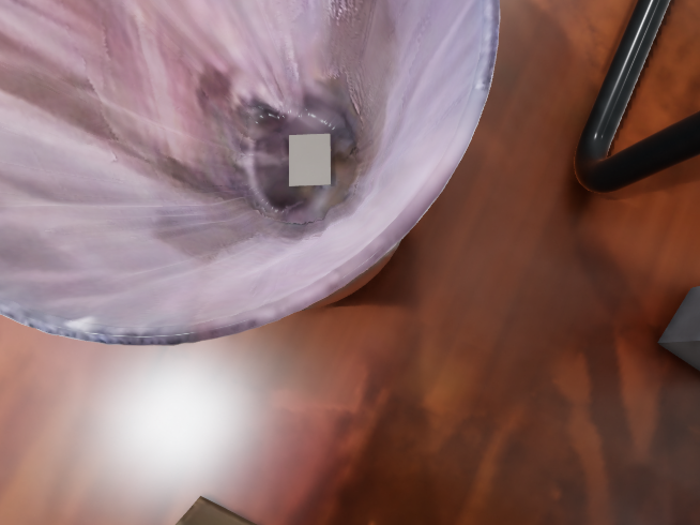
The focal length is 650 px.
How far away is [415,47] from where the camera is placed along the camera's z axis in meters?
0.321

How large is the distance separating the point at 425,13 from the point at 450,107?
0.229 feet

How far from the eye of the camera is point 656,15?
1.623 ft

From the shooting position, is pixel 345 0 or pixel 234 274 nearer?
pixel 234 274

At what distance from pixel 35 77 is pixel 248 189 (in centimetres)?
19.3

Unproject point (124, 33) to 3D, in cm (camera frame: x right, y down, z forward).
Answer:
(-13.4, -13.7, 38.8)

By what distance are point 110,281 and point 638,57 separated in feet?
1.387

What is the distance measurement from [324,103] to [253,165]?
7.4 cm

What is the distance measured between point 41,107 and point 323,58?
19.1cm

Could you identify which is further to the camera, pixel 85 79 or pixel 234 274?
pixel 85 79

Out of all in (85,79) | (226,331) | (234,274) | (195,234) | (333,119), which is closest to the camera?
(226,331)

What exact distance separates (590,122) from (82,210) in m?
0.368

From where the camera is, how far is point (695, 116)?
36.2cm

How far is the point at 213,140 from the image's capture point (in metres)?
0.488

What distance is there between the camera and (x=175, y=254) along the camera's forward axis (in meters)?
0.368

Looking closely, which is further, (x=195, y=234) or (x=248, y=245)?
(x=248, y=245)

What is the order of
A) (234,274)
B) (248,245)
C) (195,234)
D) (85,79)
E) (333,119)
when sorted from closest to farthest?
(234,274) → (85,79) → (195,234) → (248,245) → (333,119)

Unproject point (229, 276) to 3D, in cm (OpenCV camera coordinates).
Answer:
(-5.8, 0.7, 31.7)

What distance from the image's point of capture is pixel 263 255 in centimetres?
39.7

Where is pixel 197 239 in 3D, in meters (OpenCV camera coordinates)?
(-0.094, -0.015, 0.405)

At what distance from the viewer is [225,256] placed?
399mm

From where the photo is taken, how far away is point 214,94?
0.482m

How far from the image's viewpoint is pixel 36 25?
1.108 feet
